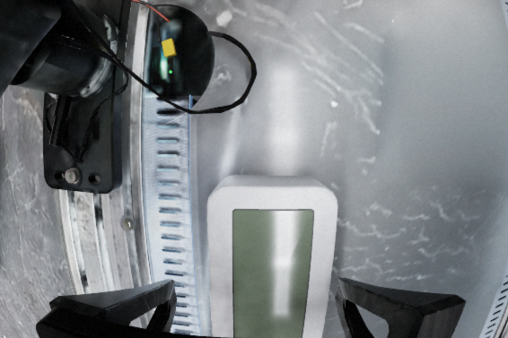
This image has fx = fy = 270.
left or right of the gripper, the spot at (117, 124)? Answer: Going by the photo, left.
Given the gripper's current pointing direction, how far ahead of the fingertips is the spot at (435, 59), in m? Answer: Close to 0.058 m.
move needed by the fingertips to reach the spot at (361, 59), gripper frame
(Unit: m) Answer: About 0.081 m right, 0.146 m up and 0.060 m forward.
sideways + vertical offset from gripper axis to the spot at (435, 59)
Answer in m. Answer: To center the spot at (435, 59) on the tool axis, the gripper moves 0.155 m right and 0.153 m up.
